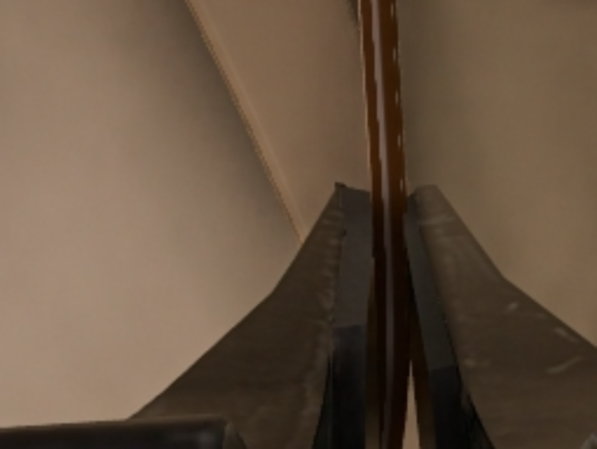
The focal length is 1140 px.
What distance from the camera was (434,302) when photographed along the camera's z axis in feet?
0.336

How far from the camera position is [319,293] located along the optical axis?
0.353 feet

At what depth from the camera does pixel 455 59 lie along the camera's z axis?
0.590 ft

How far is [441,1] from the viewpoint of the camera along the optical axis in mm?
177

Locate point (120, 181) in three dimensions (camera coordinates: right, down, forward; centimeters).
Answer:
(-2.8, -0.7, 18.2)

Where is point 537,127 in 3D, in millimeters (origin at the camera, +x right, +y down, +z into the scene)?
(39, -16, 185)

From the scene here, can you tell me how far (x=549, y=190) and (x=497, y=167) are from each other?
0.010 meters

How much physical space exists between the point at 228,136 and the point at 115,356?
0.042 m

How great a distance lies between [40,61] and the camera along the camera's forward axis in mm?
175

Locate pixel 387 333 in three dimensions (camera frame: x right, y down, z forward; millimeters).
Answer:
(11, 13, 138)

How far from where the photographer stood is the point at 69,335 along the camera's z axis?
191 millimetres

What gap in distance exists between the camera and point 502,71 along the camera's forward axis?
0.594 feet

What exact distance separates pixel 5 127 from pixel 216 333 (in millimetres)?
48

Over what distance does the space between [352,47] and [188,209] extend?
0.132ft

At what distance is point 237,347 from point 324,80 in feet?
0.249

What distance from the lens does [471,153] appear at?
186mm

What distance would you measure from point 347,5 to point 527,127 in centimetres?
4.1

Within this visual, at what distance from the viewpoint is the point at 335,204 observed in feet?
0.444
